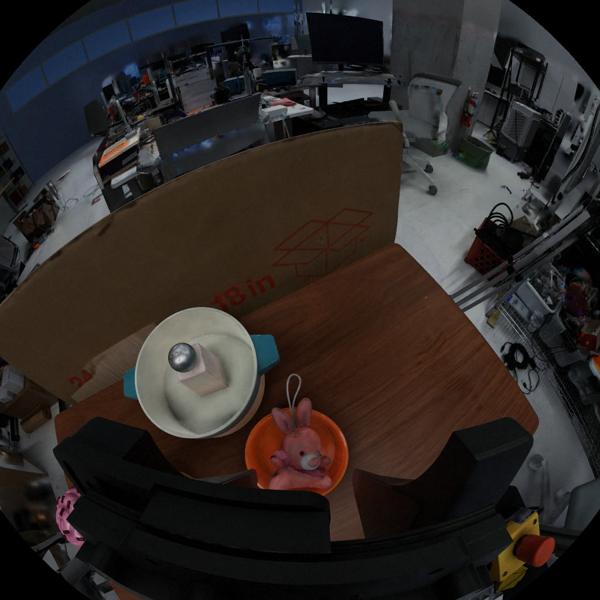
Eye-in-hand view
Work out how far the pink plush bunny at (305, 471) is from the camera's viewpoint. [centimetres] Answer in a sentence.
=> The distance from the camera to the pink plush bunny at (305, 471) is 17.8 cm.
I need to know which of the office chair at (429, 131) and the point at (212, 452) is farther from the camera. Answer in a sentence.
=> Of the office chair at (429, 131) and the point at (212, 452), the one sitting further away is the office chair at (429, 131).
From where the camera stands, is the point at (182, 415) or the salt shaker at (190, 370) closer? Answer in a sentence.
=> Measured from the camera, the closer of the point at (182, 415) and the salt shaker at (190, 370) is the salt shaker at (190, 370).
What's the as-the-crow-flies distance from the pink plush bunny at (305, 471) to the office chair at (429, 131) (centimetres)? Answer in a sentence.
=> Measured point to point, the pink plush bunny at (305, 471) and the office chair at (429, 131) are 194.7 cm apart.
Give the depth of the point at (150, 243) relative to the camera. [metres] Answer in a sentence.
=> The distance between the lens and the point at (150, 243) is 0.210 m.
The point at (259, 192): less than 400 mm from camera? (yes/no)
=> Yes
